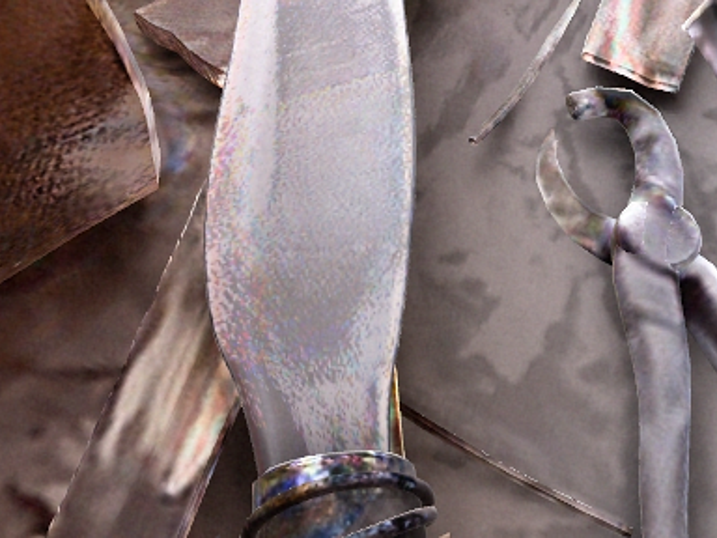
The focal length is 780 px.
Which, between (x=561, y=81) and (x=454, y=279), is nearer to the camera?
(x=454, y=279)

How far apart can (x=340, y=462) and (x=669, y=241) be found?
10.8 centimetres

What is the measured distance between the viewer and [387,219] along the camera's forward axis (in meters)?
0.181

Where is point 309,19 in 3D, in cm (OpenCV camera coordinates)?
(-1.3, -6.7, 20.9)

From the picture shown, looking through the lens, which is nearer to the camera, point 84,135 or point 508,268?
point 84,135

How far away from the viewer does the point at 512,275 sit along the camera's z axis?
8.15 inches

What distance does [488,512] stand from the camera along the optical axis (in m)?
0.184

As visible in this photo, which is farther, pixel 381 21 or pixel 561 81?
pixel 561 81

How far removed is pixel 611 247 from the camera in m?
0.206

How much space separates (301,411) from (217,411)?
3.1cm

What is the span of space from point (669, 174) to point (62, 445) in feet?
0.556

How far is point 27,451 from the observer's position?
0.187 meters

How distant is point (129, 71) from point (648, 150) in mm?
138

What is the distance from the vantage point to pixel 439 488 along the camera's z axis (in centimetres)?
18.6

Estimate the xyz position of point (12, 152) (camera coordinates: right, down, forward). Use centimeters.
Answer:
(-6.7, -2.2, 15.1)

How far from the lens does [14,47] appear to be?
5.32 inches

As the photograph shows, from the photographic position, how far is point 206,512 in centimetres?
18.3

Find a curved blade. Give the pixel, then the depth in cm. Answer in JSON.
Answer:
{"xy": [299, 135], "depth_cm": 19.3}

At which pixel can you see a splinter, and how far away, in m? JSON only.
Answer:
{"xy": [568, 15], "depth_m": 0.241}
